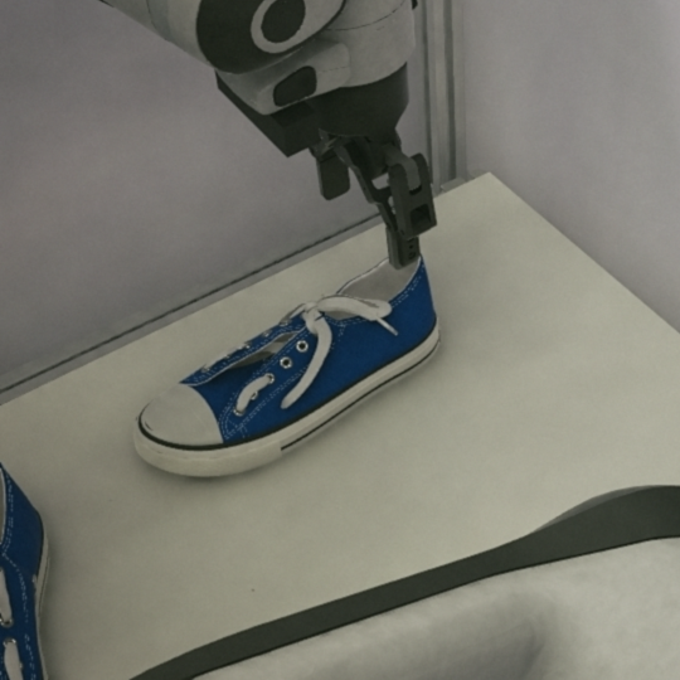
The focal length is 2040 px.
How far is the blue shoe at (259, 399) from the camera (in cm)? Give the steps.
Actual size ≈ 24.4 cm
Opposite edges: (153, 465), (431, 293)
Apparent size = √((431 − 153)² + (465 − 293)²) = 327 px
Depth = focal length × actual size ÷ apparent size = 2040 × 24.4 ÷ 327 = 152.2 cm
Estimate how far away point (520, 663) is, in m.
0.595
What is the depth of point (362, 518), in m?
1.451
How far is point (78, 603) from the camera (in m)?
1.398
